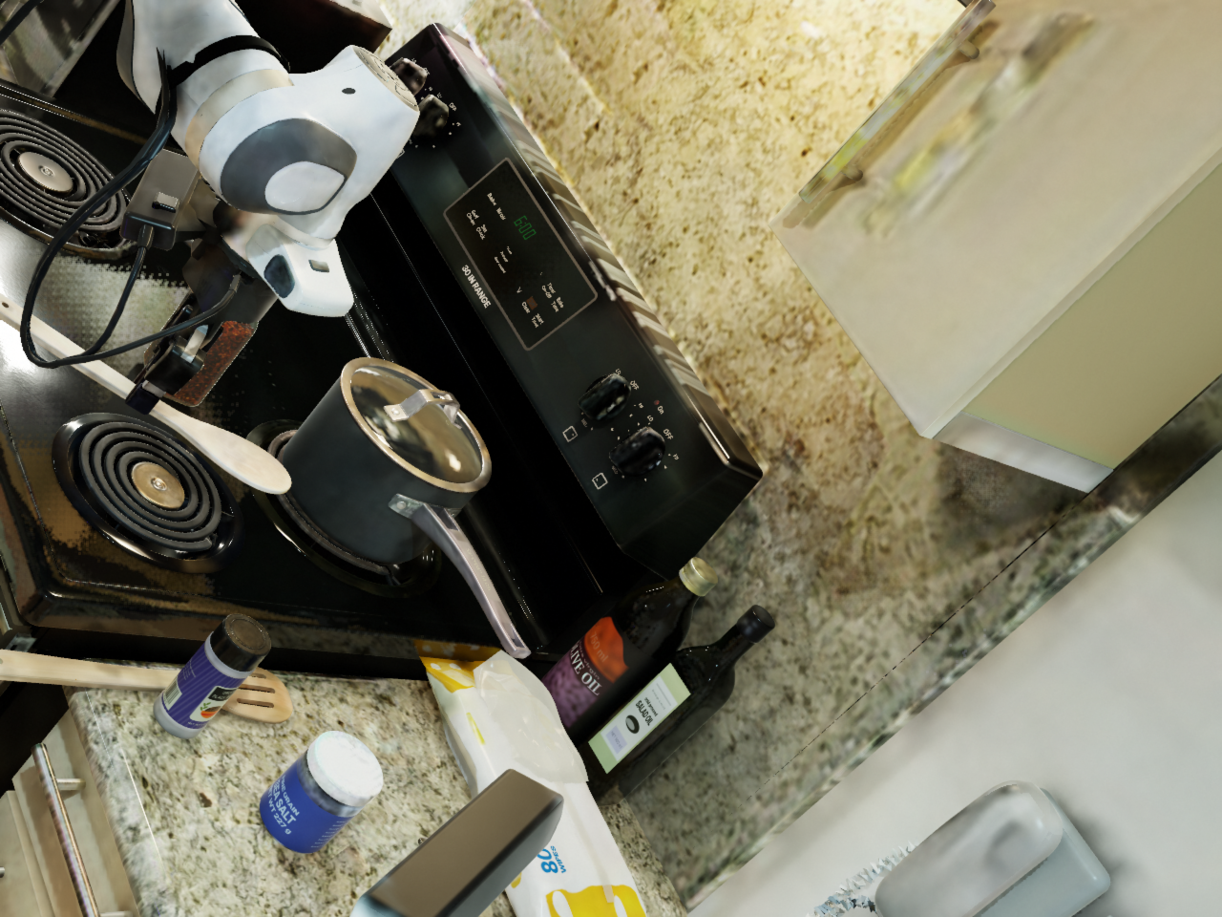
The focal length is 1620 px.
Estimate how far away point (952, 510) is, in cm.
150.4
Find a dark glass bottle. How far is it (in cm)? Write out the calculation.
Location: (661, 693)
Edges: (638, 684), (689, 738)
Span in pixels = √((689 − 638)² + (738 − 684)²) = 74 px
Real span ≈ 7.7 cm
Depth = focal length × real span / span in pixels = 1620 × 7.7 / 74 = 168.6 cm
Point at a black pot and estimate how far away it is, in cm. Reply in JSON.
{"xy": [379, 499], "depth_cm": 151.5}
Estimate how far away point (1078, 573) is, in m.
1.429
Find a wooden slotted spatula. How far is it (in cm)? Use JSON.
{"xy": [82, 676], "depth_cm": 128.5}
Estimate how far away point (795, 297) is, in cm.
165.6
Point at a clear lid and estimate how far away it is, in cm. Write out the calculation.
Location: (389, 401)
Edges: (340, 382), (491, 467)
Span in pixels = √((491 − 340)² + (467 − 382)²) = 173 px
Real span ≈ 17.6 cm
Depth = focal length × real span / span in pixels = 1620 × 17.6 / 173 = 164.8 cm
